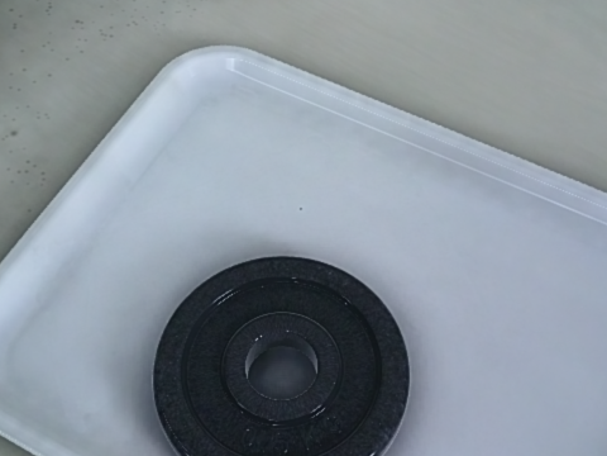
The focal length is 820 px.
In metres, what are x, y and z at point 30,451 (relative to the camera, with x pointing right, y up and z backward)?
(-0.093, -0.076, -0.282)

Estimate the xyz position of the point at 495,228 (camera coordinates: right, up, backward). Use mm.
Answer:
(79, 0, -341)

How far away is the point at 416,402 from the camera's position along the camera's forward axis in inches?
11.88

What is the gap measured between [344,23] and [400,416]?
0.208m

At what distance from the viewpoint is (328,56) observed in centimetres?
39.8

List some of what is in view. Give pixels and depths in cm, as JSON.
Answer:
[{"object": "black plate", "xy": [192, 373], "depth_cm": 29.5}]

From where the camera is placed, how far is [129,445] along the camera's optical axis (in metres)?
0.293

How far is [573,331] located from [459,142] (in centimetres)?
9.2

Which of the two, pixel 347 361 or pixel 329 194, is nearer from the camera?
pixel 347 361

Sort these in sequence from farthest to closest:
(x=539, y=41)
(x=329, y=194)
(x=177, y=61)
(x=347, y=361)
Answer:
(x=539, y=41) → (x=177, y=61) → (x=329, y=194) → (x=347, y=361)

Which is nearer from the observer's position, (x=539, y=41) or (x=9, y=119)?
(x=9, y=119)

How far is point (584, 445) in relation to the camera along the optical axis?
0.293m

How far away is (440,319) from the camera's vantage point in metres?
0.319

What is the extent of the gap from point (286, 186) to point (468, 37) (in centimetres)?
12.8

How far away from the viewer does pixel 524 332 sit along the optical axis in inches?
12.46

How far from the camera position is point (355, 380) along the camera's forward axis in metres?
0.293

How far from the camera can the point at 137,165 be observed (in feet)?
1.170

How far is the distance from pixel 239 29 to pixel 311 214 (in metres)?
0.116
